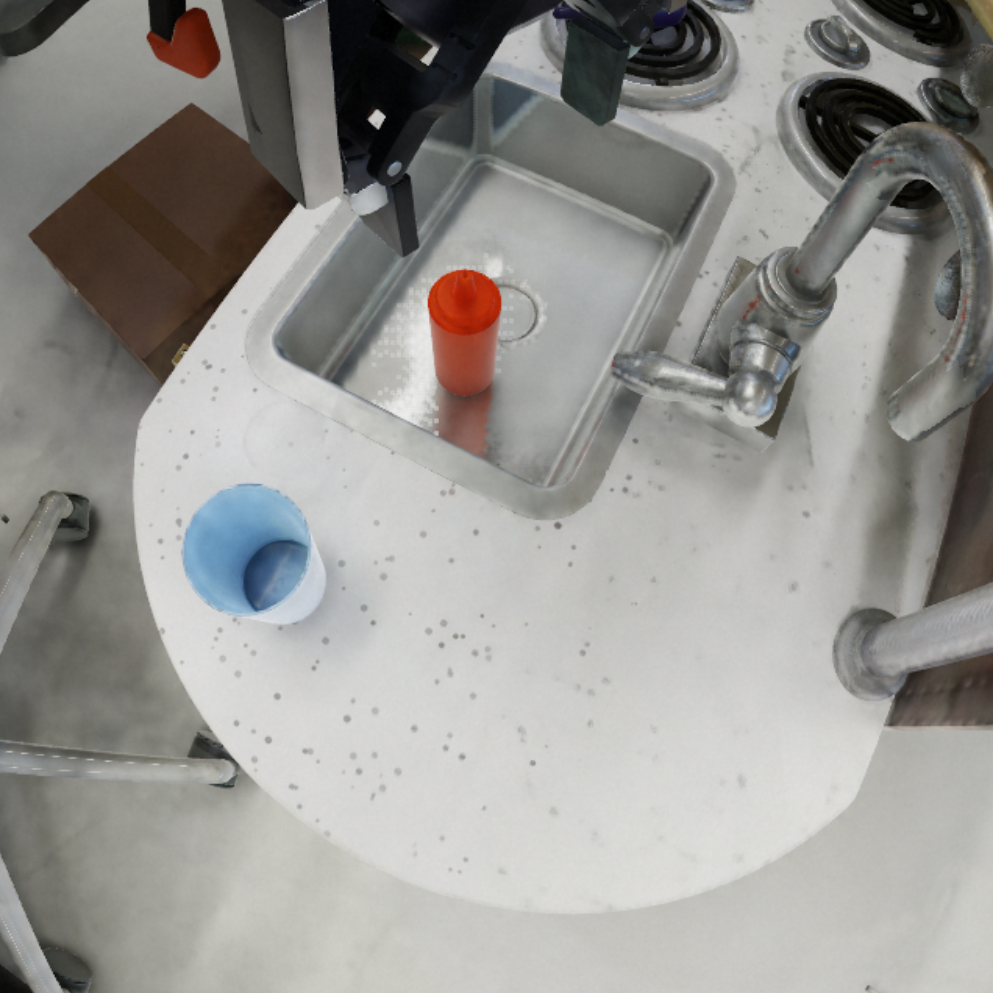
* **the blue cup at pixel (255, 572) est. width:** 0.050 metres
* **farther target (the blue cup at pixel (255, 572), the red sauce bottle):** The red sauce bottle
